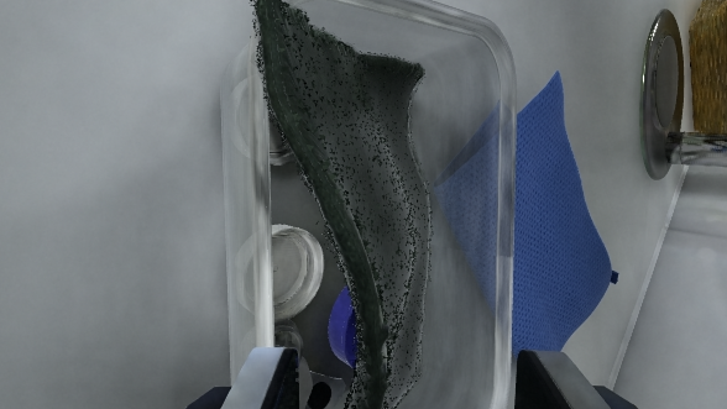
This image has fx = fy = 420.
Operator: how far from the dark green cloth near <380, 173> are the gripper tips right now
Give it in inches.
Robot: 2.2 inches
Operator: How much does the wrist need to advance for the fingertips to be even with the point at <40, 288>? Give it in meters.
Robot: 0.041 meters
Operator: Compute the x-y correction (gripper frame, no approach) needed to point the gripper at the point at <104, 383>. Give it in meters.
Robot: 0.083 meters to the left; 0.030 meters down
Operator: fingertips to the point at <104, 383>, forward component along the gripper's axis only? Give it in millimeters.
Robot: 50 millimeters
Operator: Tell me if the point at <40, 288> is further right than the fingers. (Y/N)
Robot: N
